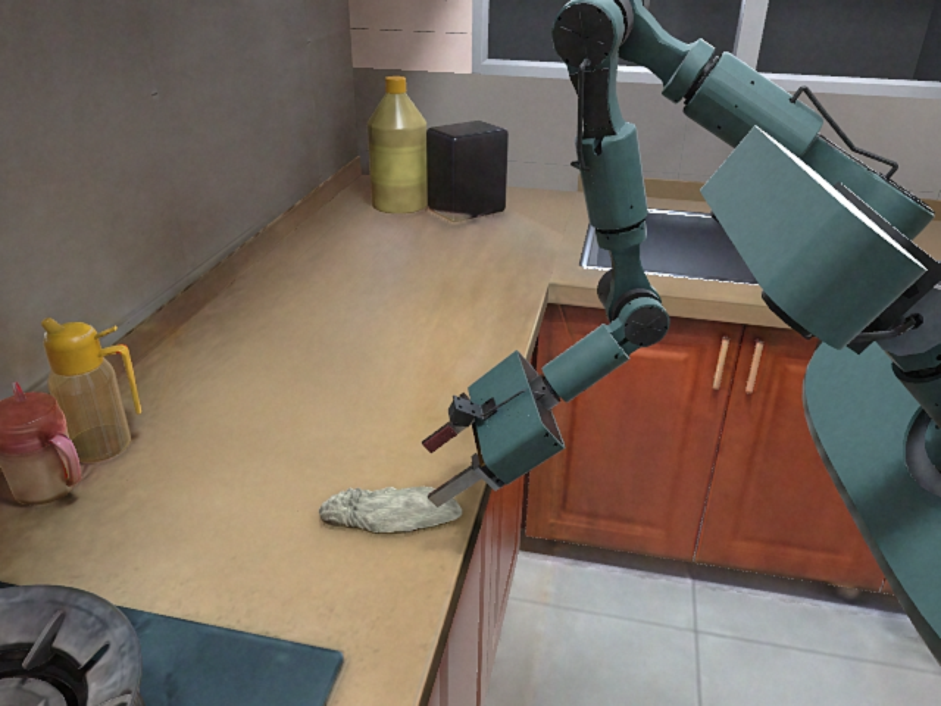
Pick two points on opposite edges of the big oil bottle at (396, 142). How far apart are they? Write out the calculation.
Real size ~ 30.7 cm
Opposite edges: (396, 76), (396, 213)
Size in the image = 213 - 76 = 137 px
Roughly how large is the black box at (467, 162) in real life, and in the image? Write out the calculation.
Real size ~ 22.2 cm
Opposite edges: (467, 122), (467, 219)
Size in the image = 219 - 122 = 97 px
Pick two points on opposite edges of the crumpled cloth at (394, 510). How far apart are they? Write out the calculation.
Real size ~ 16.5 cm
Opposite edges: (319, 510), (461, 510)
Size in the image = 461 - 319 = 142 px
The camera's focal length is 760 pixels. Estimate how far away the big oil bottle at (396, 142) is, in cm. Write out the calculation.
Distance = focal length * real size / size in the image = 760 * 30.7 / 137 = 170.3 cm
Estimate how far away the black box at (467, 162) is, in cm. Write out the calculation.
Distance = focal length * real size / size in the image = 760 * 22.2 / 97 = 173.9 cm
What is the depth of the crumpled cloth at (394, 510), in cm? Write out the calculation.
Distance = focal length * real size / size in the image = 760 * 16.5 / 142 = 88.3 cm
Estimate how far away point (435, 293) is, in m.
1.442
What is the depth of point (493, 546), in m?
1.287
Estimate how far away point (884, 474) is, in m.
0.420
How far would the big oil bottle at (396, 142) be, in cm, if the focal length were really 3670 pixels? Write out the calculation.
Distance = focal length * real size / size in the image = 3670 * 30.7 / 137 = 822.4 cm
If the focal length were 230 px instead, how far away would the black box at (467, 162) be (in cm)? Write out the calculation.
Distance = focal length * real size / size in the image = 230 * 22.2 / 97 = 52.6 cm
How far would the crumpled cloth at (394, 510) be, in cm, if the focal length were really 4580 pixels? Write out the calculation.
Distance = focal length * real size / size in the image = 4580 * 16.5 / 142 = 532.2 cm
